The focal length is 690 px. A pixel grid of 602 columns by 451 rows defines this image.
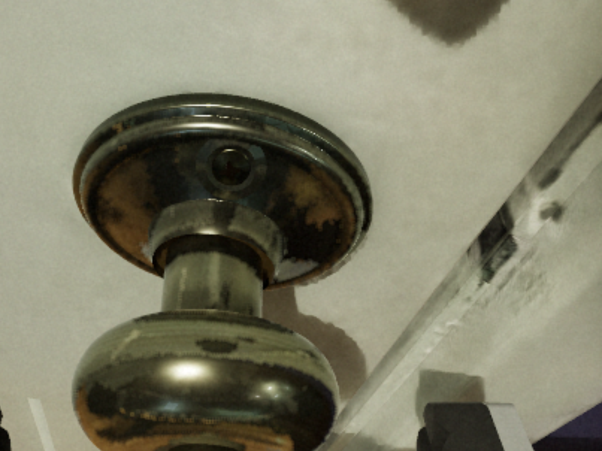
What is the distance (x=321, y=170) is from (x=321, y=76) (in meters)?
0.020

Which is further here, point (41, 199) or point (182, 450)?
point (41, 199)

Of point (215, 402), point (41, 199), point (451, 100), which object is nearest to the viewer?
point (215, 402)

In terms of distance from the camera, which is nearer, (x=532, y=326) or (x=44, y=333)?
(x=532, y=326)

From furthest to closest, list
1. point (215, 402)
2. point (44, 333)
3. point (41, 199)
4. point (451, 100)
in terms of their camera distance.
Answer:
point (44, 333)
point (41, 199)
point (451, 100)
point (215, 402)

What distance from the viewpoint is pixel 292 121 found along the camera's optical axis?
5.26 inches

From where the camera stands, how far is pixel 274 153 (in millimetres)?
135

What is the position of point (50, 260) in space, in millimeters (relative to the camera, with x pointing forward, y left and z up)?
(187, 70, -10)

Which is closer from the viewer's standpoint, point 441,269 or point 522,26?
point 522,26

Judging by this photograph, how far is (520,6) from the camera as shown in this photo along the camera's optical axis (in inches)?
4.54

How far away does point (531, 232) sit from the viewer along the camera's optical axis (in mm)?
164

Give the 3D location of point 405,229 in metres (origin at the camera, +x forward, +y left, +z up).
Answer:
(0.167, -0.025, -0.001)

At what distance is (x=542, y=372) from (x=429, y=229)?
51 millimetres

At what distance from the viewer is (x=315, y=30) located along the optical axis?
120 mm

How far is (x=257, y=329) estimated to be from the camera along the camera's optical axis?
0.390 feet

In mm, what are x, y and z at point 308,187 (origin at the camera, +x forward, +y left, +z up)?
(143, -1, 8)

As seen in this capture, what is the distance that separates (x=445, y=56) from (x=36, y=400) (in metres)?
0.244

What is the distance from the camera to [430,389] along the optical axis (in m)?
0.216

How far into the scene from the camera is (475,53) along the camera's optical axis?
123mm

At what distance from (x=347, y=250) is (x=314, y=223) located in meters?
0.015

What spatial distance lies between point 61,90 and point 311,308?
9.9 centimetres

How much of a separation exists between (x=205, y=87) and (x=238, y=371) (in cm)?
5.5

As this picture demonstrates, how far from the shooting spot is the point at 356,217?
0.499 feet
